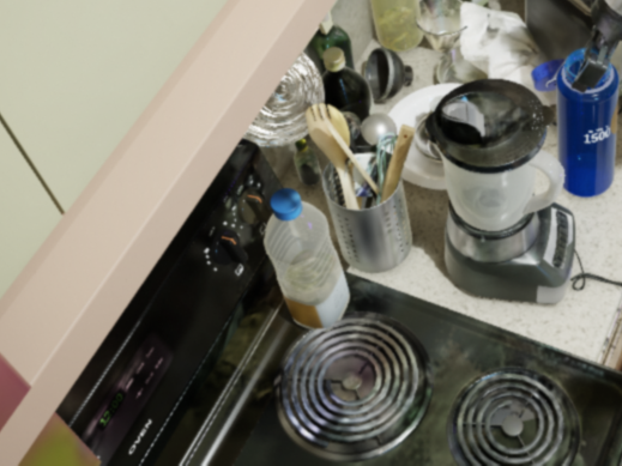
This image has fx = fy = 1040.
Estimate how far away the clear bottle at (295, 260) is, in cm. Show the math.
Physical span ≈ 8.9 cm
Endpoints: (274, 268), (334, 248)
Span in pixels = sqrt((334 - 274)^2 + (268 - 248)^2) = 63 px
Distance from the camera = focal length * physical span / span in pixels = 1040 * 8.9 / 63 = 146.9 cm
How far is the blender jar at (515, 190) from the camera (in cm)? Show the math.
Physical span ≈ 15.8 cm
Endpoints: (447, 187), (560, 192)
Span in pixels = sqrt((560 - 447)^2 + (192 - 187)^2) = 113 px
Distance from the camera = focal length * physical span / span in pixels = 1040 * 15.8 / 113 = 145.4 cm
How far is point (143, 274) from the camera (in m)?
0.873
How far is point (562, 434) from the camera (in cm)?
141.6
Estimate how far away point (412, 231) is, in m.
1.709
